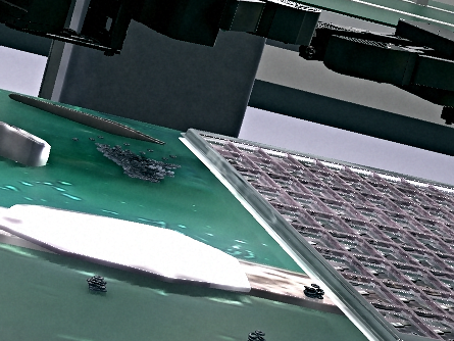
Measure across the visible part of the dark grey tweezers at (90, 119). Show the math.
Actual size ~ 13.5 cm
Endpoints: (11, 93), (164, 144)
Size in pixels = sqrt((164 - 11)**2 + (144 - 93)**2) = 161 px
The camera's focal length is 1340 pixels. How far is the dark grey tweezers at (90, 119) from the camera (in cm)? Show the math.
Depth = focal length * actual size / size in pixels = 1340 * 13.5 / 161 = 112.4 cm
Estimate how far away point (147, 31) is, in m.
1.253
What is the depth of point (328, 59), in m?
1.034
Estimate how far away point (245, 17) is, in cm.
95.8
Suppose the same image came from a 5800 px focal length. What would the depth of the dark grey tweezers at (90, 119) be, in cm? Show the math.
Depth = focal length * actual size / size in pixels = 5800 * 13.5 / 161 = 486.3 cm
